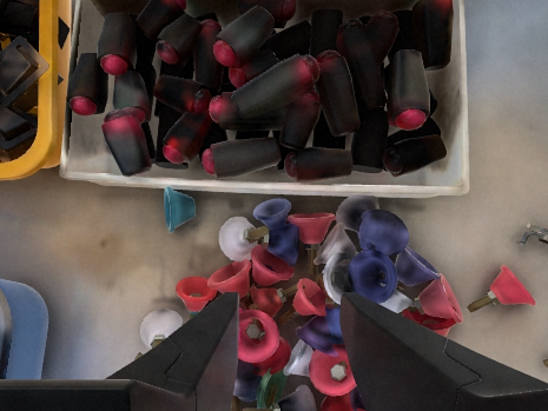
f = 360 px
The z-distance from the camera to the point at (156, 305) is 21 cm.
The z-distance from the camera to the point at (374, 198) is 20 cm.
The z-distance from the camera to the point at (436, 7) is 18 cm.
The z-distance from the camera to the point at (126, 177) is 17 cm.
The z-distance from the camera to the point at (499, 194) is 21 cm.
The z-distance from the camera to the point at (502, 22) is 22 cm.
